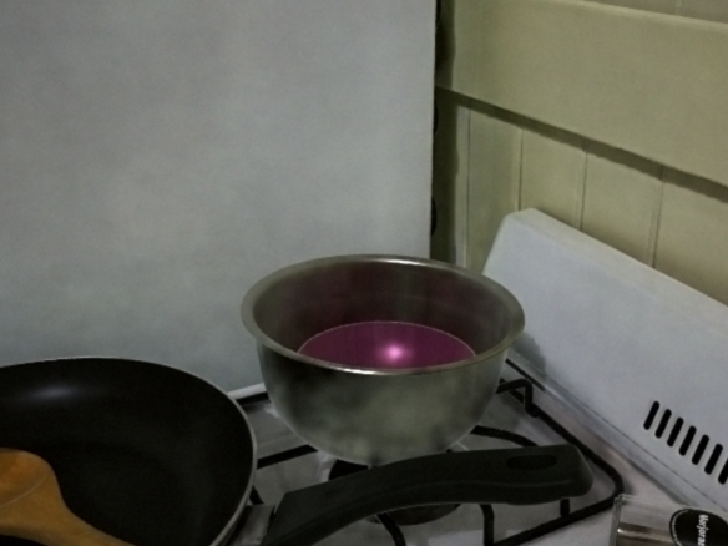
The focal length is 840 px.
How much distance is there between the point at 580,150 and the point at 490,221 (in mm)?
158

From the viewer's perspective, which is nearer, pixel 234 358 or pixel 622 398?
pixel 622 398

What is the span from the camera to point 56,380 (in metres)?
0.578

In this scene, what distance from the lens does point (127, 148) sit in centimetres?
62.0

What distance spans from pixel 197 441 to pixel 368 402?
131 mm

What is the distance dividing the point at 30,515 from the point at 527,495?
0.259 metres

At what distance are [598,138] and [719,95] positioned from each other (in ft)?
0.386

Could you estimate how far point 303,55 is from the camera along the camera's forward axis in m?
0.655

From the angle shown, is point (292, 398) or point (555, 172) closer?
point (292, 398)

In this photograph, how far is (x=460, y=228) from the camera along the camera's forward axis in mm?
872

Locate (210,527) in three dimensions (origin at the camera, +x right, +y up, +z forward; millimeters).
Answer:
(-84, -140, 466)

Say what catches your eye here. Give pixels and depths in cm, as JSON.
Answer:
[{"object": "wooden spoon", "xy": [8, 502], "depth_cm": 47.8}]

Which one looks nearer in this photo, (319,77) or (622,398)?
(622,398)

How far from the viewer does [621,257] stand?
24.71 inches

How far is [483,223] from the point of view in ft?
2.727

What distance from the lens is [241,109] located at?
0.648m

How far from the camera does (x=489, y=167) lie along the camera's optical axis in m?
0.800

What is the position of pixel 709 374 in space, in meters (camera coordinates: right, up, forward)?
(0.219, -0.064, 0.522)
